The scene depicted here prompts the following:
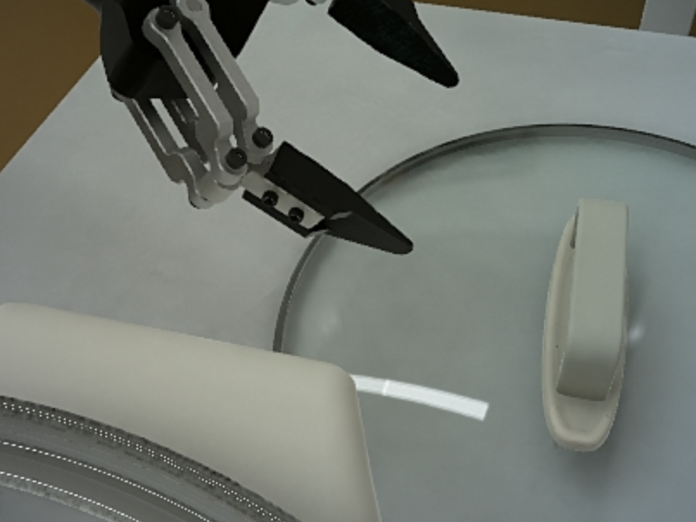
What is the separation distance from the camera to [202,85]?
0.738 feet

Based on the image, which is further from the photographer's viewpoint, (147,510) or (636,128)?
(636,128)

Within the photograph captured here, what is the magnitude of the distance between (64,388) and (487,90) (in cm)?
38.7

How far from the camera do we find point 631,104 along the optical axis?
465 mm

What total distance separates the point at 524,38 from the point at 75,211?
304 millimetres

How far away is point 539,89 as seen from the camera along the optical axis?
18.92 inches

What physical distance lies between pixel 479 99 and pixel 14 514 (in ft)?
1.277

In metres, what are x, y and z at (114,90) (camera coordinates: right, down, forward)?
(-0.075, -0.055, 0.249)

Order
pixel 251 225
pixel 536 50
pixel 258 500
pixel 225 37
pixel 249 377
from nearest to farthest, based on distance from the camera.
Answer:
1. pixel 258 500
2. pixel 249 377
3. pixel 225 37
4. pixel 251 225
5. pixel 536 50

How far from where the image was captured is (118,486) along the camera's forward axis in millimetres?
114

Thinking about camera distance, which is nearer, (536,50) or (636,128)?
(636,128)

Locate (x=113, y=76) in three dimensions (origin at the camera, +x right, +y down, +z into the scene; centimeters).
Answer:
(-7.3, -5.7, 24.1)

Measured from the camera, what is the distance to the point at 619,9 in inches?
66.85

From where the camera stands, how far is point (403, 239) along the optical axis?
0.267 meters

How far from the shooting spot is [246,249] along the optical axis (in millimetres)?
424

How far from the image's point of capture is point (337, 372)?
0.485 feet

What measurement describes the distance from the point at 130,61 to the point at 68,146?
281mm

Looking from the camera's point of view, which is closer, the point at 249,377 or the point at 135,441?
the point at 135,441

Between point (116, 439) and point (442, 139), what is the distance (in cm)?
37.5

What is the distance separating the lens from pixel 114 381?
14.8 centimetres

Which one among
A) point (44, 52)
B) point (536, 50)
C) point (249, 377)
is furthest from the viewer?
point (44, 52)

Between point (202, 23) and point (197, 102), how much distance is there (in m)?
0.027

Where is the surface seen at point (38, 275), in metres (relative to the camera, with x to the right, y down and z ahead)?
(-0.171, 0.008, 0.427)
